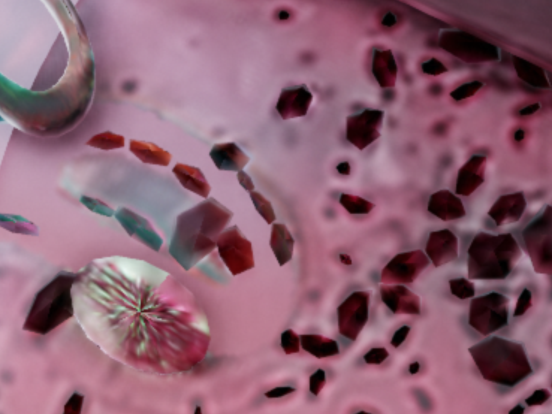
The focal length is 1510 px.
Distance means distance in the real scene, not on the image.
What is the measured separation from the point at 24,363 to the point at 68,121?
1.65 inches

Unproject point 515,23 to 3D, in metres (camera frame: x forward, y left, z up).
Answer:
(0.255, -0.038, 0.030)

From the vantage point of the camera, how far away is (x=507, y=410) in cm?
25.1

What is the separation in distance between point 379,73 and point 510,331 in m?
0.050

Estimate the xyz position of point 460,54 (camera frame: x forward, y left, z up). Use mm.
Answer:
(271, -32, 26)

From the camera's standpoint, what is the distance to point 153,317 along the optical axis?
0.806ft

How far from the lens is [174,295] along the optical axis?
9.76 inches

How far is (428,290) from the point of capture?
25.7 centimetres

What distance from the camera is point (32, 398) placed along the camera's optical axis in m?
0.243

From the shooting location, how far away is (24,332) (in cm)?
24.7

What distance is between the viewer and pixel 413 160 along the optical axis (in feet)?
0.870

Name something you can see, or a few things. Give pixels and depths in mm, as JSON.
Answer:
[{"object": "small oval disc", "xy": [145, 302], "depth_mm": 247}]

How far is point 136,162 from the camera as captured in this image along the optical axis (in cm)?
26.0
